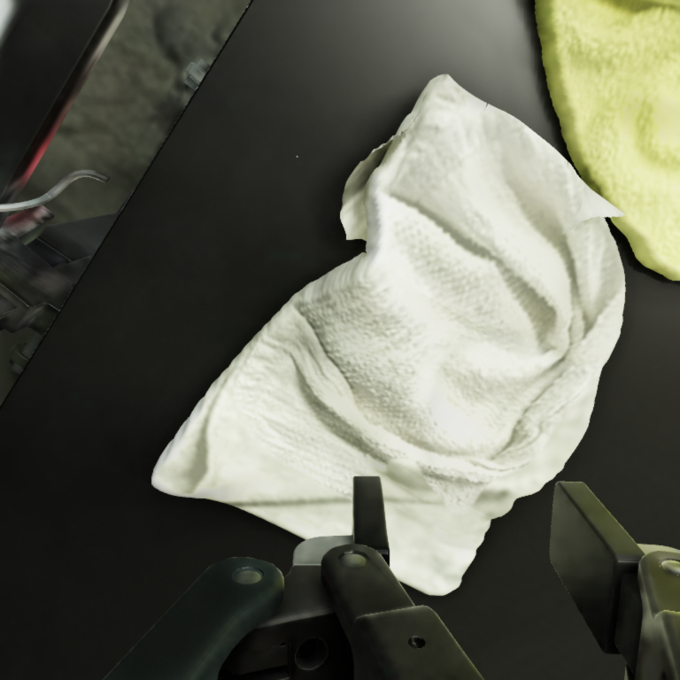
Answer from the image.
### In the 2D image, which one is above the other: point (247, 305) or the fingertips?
Point (247, 305).

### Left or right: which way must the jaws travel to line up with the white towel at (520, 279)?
Right.

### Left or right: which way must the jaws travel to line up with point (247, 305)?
Left.

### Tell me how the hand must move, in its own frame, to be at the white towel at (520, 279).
Right by 5.8 cm, up by 3.7 cm and forward by 17.7 cm.

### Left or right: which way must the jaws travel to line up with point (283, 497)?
Left.

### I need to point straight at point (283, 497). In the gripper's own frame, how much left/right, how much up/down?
Left by 6.5 cm and down by 9.5 cm.

